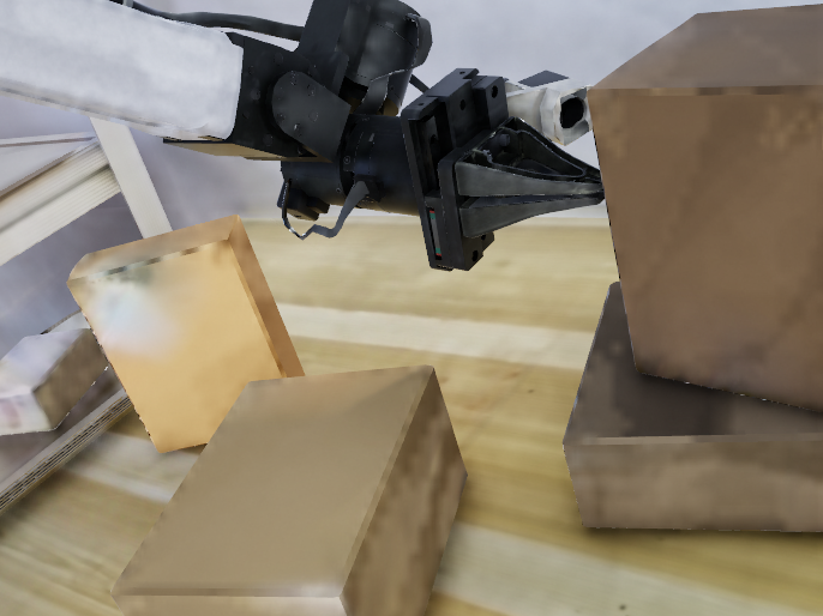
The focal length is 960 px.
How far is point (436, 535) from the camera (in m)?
0.532
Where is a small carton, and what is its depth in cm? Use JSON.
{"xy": [31, 387], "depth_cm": 76.6}
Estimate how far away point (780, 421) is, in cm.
45.5
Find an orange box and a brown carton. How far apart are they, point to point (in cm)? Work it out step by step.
Orange box: at (185, 320), depth ≈ 65.9 cm
Brown carton: at (324, 472), depth ≈ 49.2 cm
Offset in the image plane ≈ 13.5 cm
Depth offset = 65.9 − 49.2 = 16.7 cm
Total distance = √(offset in the image plane² + depth offset²) = √(13.5² + 16.7²) = 21.5 cm
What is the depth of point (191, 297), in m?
0.648
